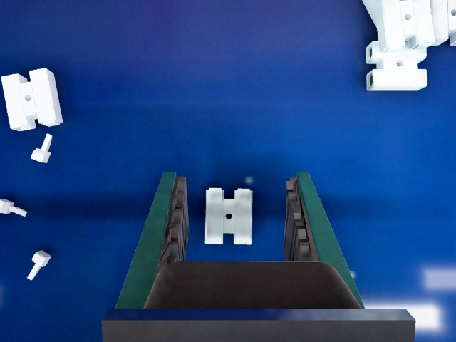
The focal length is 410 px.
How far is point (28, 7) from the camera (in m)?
0.163
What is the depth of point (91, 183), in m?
0.160
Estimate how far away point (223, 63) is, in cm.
16.2
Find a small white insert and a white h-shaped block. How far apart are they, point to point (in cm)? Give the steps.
Small white insert: pixel (37, 156), depth ~ 15.5 cm
White h-shaped block: pixel (243, 206), depth ~ 15.2 cm
Gap in the image plane ~ 8.1 cm
Depth gap = 15.5 - 15.2 = 0.3 cm
Total distance = sqrt(gap in the image plane**2 + depth gap**2) = sqrt(8.1**2 + 0.3**2) = 8.1 cm
